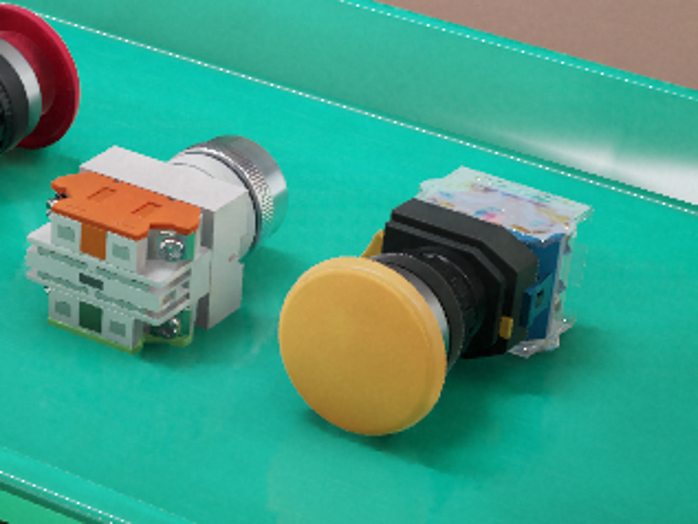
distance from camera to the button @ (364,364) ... 0.553 m
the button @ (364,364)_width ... 0.037 m
